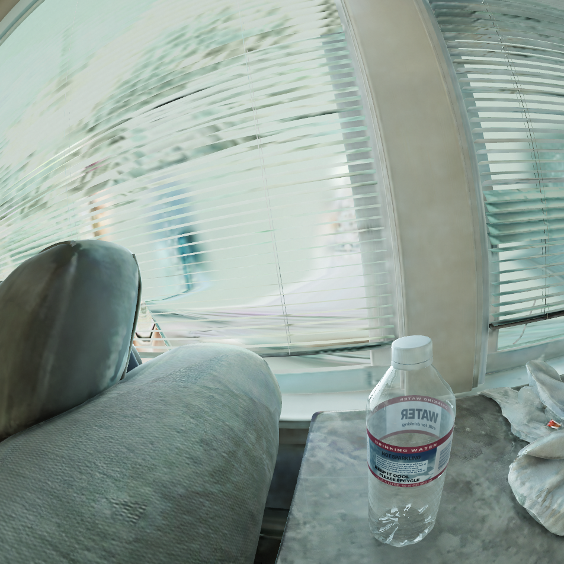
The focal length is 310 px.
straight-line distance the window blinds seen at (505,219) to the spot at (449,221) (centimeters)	11.1
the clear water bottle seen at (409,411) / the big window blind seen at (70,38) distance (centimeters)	112.2
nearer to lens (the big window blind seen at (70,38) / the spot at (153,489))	spot at (153,489)
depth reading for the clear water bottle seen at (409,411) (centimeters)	16.5
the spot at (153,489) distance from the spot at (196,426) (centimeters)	7.1
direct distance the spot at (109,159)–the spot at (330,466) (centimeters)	72.1
